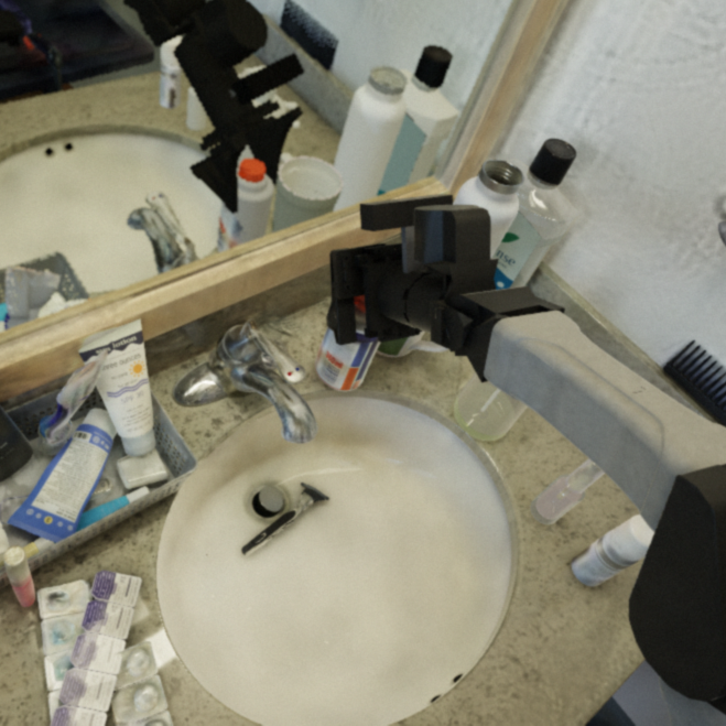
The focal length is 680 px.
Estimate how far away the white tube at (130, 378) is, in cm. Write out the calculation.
True span ≈ 11.1 cm
Opposite edges: (108, 333), (153, 425)
Span in the image = √((153 - 108)² + (425 - 333)²) = 102 px
Depth = focal length × true span / span in the image = 680 × 11.1 / 102 = 74.0 cm
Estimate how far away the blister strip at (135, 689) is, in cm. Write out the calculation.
True span ≈ 4.2 cm
Opposite edges: (112, 695), (160, 683)
Span in the image = √((160 - 112)² + (695 - 683)²) = 49 px
Depth = focal length × true span / span in the image = 680 × 4.2 / 49 = 58.3 cm
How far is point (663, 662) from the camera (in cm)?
38.6
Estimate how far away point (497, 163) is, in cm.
80.5
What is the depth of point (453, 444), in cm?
88.1
